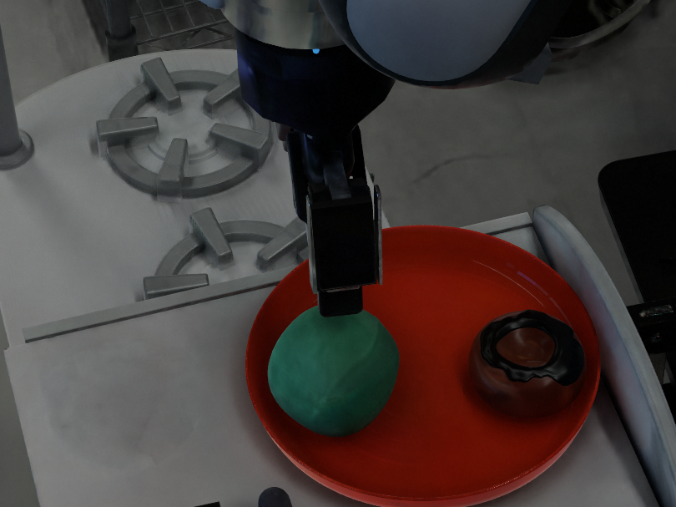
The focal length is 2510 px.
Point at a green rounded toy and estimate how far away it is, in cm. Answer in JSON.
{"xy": [345, 384], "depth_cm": 125.5}
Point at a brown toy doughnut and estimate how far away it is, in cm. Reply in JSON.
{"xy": [524, 373], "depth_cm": 127.0}
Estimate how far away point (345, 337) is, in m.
1.26
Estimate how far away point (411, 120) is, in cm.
258.3
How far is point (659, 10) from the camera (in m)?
2.66
